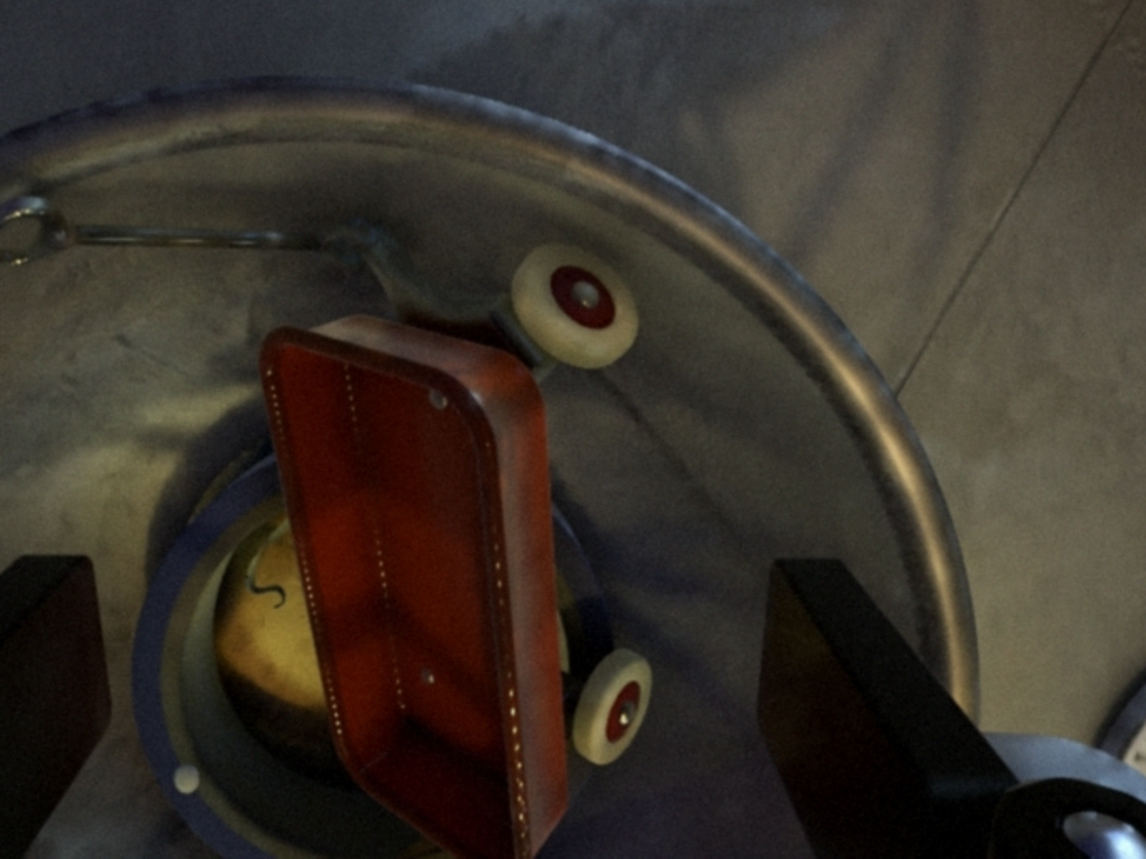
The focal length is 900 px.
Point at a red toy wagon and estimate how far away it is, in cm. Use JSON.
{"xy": [396, 611], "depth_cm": 17.8}
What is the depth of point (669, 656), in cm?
19.6
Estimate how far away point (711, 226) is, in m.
0.12
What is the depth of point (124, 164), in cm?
11.7
